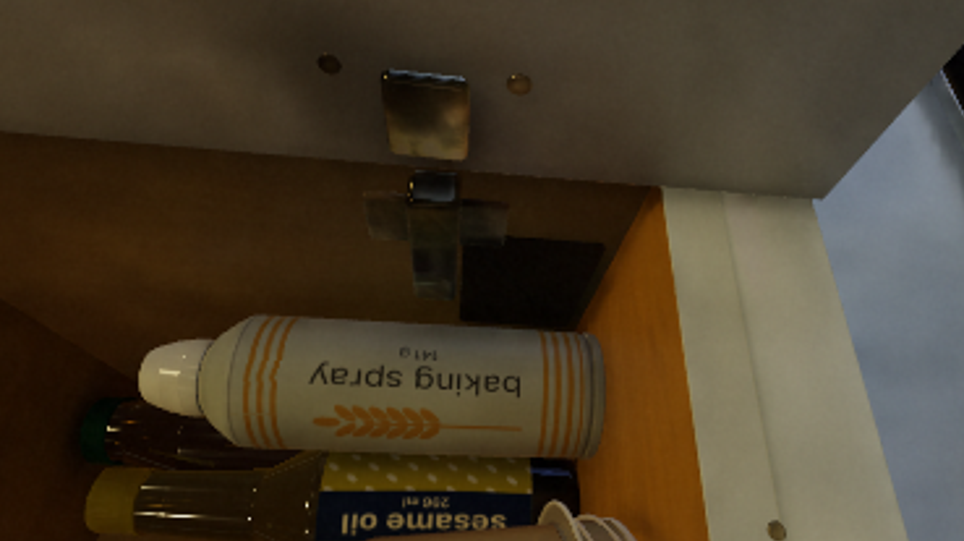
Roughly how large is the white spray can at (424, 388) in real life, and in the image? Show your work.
Physical span: about 18.9 cm
Endpoints: (138, 377), (605, 395)
Span in pixels = sqrt((605 - 138)^2 + (395 - 377)^2) = 467 px
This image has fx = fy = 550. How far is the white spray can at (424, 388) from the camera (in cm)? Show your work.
Depth = focal length * physical span / span in pixels = 550 * 18.9 / 467 = 22.3 cm
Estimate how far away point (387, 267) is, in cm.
23.6
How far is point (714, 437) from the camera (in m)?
0.138
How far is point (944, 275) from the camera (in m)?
0.559
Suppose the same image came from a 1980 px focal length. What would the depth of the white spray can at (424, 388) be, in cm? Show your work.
Depth = focal length * physical span / span in pixels = 1980 * 18.9 / 467 = 80.1 cm
